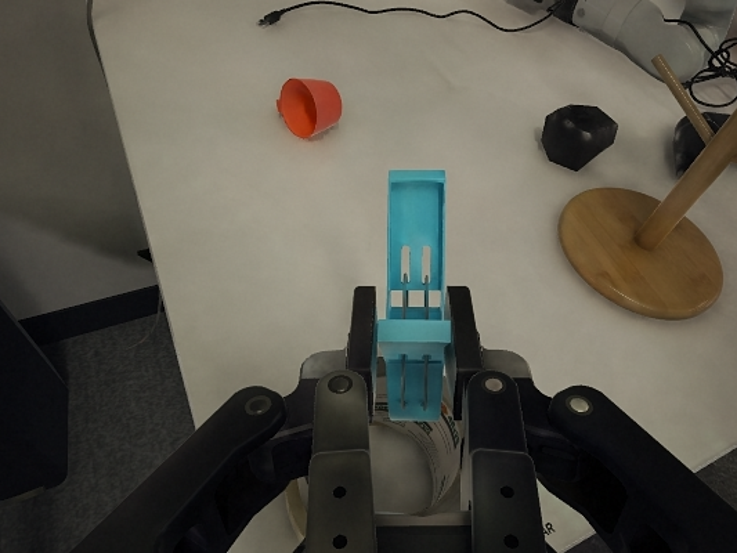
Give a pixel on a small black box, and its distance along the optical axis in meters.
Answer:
[595, 134], 0.523 meters

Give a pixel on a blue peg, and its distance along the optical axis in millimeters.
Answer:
(409,350), 158 millimeters

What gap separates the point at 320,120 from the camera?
505 millimetres

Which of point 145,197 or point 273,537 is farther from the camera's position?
point 145,197

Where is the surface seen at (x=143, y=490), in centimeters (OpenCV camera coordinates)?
(-4.3, 4.1, 9.9)

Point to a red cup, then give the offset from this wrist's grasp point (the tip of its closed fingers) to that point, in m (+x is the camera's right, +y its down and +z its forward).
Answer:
[300, 98], offset (-0.086, -0.200, 0.380)

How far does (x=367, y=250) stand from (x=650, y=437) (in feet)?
1.172

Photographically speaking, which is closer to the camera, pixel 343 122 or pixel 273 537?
pixel 273 537

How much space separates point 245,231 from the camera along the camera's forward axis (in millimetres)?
447

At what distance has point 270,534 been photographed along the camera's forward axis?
1.006 feet

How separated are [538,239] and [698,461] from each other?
0.745 feet

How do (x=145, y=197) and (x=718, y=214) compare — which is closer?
(x=145, y=197)

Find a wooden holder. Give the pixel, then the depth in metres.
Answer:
(649, 271), 0.458 metres

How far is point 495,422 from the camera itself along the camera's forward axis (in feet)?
0.355

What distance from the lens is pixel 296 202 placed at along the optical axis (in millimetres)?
476

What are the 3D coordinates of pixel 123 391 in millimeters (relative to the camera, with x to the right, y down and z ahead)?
(-517, 245, 1101)

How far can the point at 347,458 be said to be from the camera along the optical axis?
0.098 metres

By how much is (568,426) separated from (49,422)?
3.499 feet

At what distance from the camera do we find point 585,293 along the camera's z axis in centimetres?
45.1

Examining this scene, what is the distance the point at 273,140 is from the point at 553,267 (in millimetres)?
308

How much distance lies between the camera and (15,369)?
84.9 centimetres
